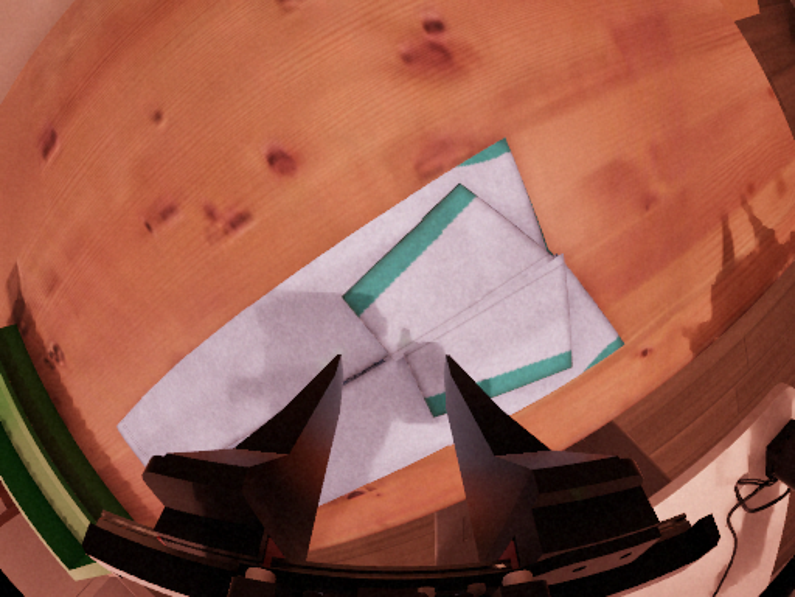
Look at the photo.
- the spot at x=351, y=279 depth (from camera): 0.236 m
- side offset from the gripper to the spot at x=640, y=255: 0.185 m right
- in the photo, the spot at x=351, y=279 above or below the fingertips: above
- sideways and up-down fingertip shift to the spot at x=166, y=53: 0.211 m left and 0.178 m up
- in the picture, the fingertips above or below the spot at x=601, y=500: above
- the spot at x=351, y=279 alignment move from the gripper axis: 0.029 m left and 0.011 m down
